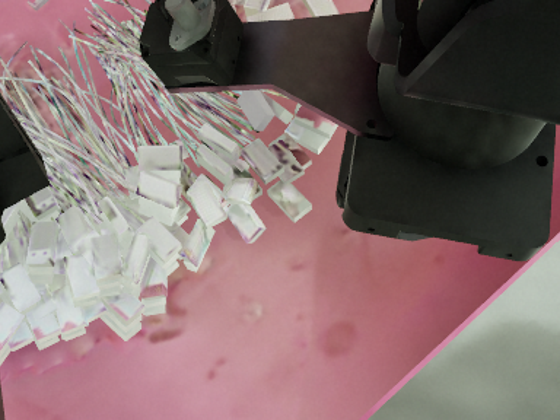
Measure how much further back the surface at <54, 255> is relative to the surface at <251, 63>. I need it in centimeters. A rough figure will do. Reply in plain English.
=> 12 cm behind.
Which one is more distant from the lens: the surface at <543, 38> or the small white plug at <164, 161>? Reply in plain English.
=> It's the small white plug at <164, 161>.
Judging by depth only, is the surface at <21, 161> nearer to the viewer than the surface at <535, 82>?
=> No.
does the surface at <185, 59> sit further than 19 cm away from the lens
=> Yes.
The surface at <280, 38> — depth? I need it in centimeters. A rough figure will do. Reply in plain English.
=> About 31 cm from the camera.
